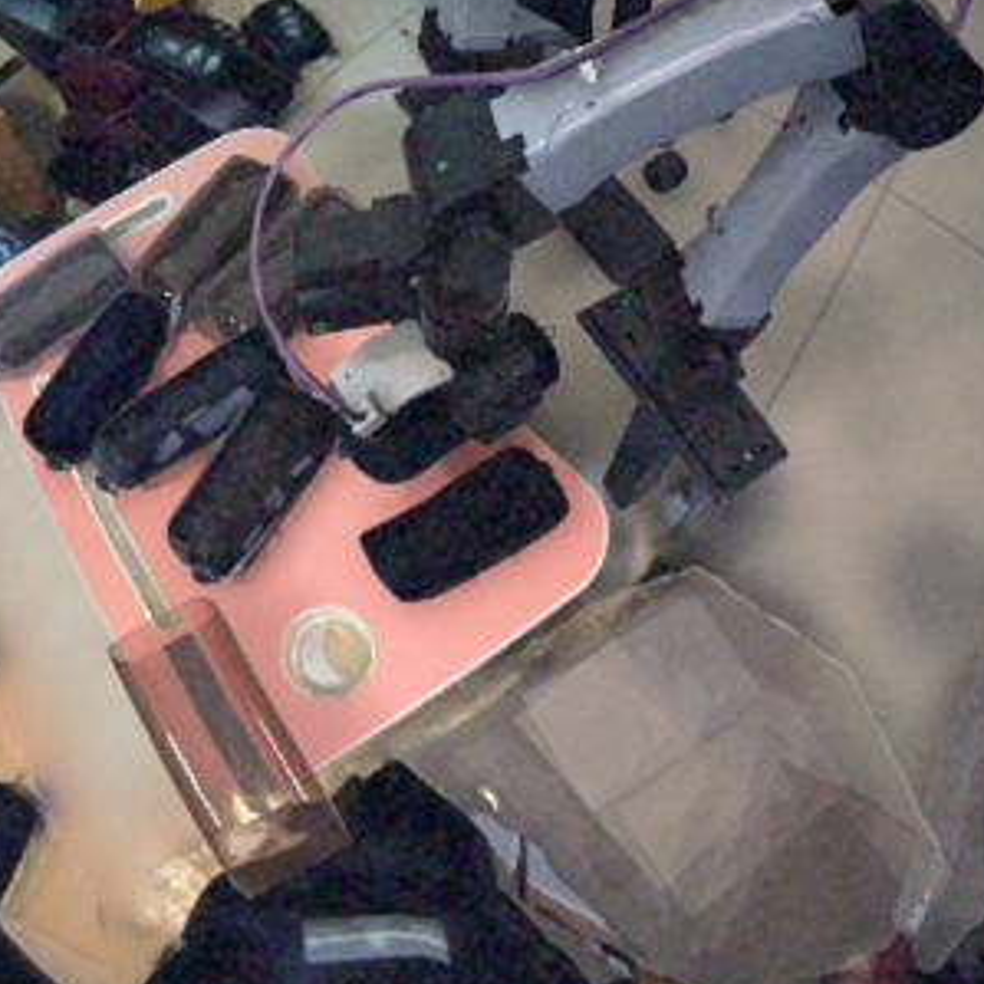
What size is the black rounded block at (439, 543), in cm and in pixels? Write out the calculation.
Actual size ≈ 15.3 cm
Opposite edges: (378, 581), (552, 474)
Apparent size = √((552 − 378)² + (581 − 474)²) = 204 px
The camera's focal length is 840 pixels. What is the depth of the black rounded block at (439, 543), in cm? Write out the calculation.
Depth = focal length × actual size / apparent size = 840 × 15.3 / 204 = 63.0 cm
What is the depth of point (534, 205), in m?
0.40
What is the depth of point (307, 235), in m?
0.46
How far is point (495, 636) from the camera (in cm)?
62.2
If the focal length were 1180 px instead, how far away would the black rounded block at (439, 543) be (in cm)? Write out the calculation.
Depth = focal length × actual size / apparent size = 1180 × 15.3 / 204 = 88.5 cm
